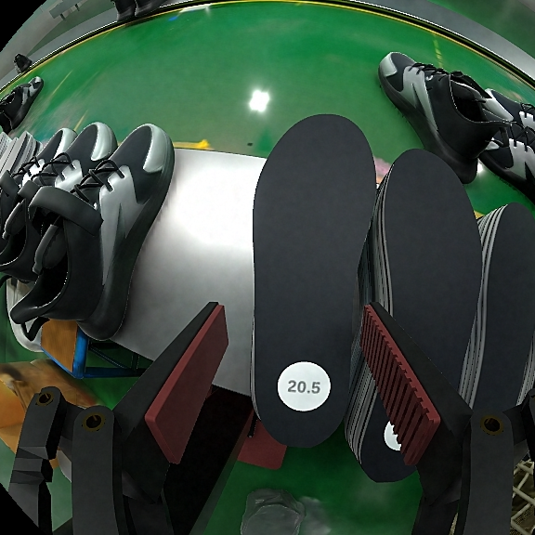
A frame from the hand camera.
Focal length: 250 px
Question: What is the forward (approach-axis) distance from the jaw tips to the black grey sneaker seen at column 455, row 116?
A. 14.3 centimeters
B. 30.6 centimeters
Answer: A

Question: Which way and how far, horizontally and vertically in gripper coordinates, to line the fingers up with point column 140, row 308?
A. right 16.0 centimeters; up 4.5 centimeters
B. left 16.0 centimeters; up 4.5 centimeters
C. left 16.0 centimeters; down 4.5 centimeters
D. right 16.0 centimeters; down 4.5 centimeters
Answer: C

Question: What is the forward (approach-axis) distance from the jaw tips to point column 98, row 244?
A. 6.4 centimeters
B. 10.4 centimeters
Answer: A

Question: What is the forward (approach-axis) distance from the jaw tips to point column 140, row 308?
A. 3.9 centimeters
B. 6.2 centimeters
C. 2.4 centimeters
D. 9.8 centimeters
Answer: D

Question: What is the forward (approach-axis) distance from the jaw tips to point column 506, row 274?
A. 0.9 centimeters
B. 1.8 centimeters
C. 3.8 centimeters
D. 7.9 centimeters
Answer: C

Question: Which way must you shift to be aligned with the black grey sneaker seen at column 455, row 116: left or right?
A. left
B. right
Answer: B

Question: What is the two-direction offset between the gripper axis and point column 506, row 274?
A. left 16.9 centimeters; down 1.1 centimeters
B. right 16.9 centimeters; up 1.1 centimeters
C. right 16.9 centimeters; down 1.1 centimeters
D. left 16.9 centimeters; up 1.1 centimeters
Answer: B

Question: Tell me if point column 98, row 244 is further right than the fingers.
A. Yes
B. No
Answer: B

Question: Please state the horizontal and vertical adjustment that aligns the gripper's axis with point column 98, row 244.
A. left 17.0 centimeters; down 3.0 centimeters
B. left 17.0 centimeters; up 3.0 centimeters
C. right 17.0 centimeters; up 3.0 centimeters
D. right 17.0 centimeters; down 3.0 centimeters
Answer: B

